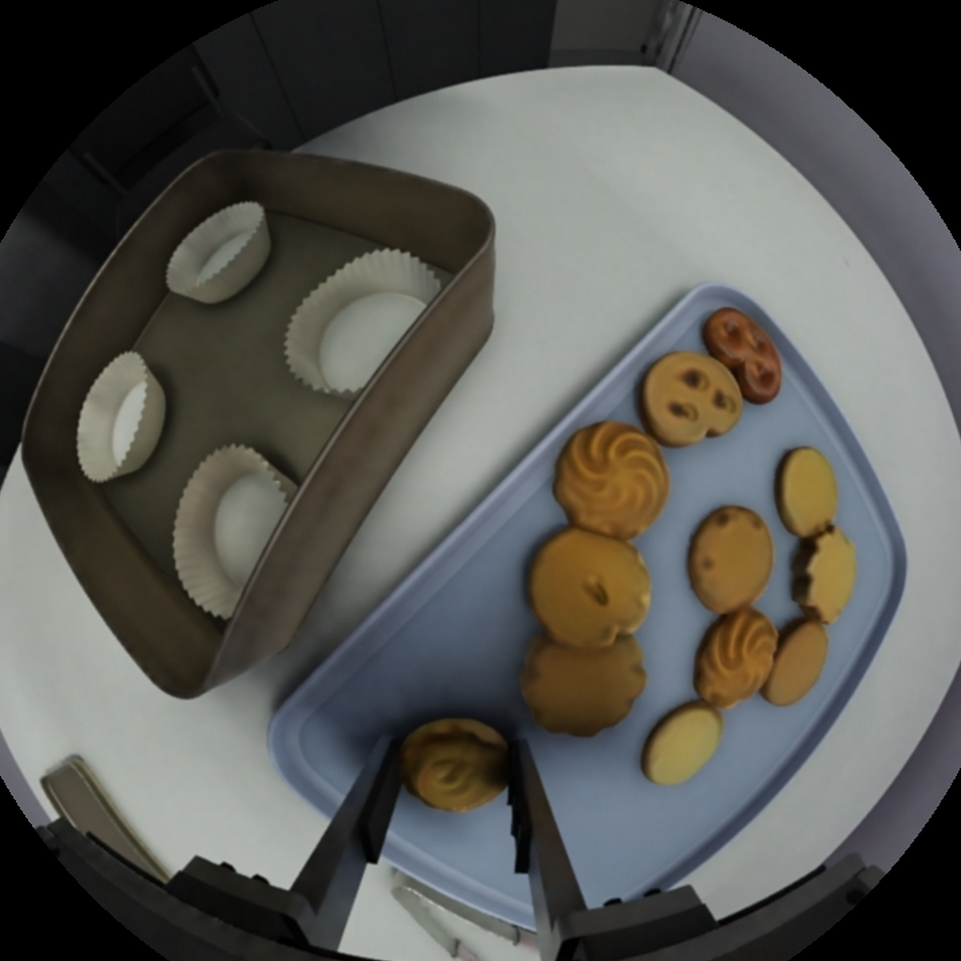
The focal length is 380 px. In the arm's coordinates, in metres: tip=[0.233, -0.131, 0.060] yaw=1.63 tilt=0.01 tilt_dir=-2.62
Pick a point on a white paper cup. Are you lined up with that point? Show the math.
White paper cup: at (125, 409)
Spot straight below the gripper: (455, 749)
Offset right in the image ~ -0.181 m
Offset up in the image ~ 0.148 m
Image right, in the arm's axes = (cos(yaw), sin(yaw)) = (cos(1.63), sin(1.63)) = (-0.059, 0.998)
Image up, in the arm's axes = (-sin(yaw), cos(yaw)) = (-0.998, -0.059)
Move = offset right * image right + offset up * image up = -0.181 * (-0.059, 0.998) + 0.148 * (-0.998, -0.059) = (-0.137, -0.189) m
Target = tip + move = (0.233, -0.131) + (-0.137, -0.189) = (0.096, -0.320) m
Length of the move = sqrt((-0.137)**2 + (-0.189)**2) = 0.233 m
Lined up (within 0.02 m)? 0.233 >= 0.02, so no
